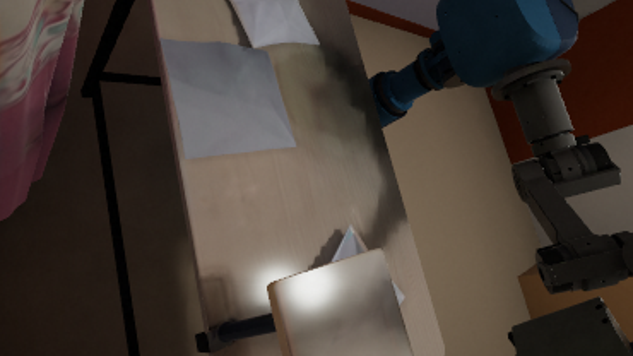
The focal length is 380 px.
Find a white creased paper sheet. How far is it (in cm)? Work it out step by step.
Position in the image: (250, 110)
Opposite edges: (217, 41), (240, 152)
Apparent size = √((240 - 217)² + (152 - 41)²) = 113 px
Actual size ≈ 21.6 cm
Depth = focal length × actual size / apparent size = 380 × 21.6 / 113 = 72.6 cm
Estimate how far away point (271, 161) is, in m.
0.70
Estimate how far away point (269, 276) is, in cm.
62.9
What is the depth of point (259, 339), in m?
0.58
